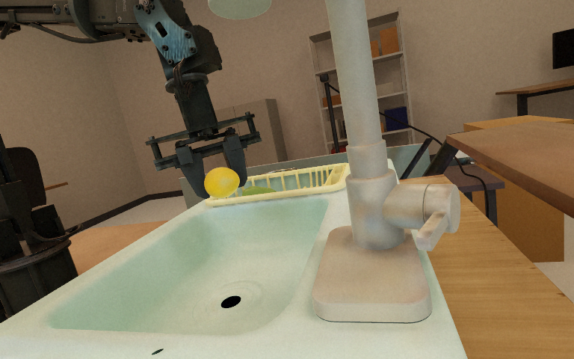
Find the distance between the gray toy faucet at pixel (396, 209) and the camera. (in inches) 6.0 in.
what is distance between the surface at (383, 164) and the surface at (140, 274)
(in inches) 9.1 in.
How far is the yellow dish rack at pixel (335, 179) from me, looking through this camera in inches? 15.2 in.
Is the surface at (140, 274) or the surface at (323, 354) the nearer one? The surface at (323, 354).
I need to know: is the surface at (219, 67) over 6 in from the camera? Yes.
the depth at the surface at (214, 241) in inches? 14.3 in.
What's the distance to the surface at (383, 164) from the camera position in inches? 6.3 in.
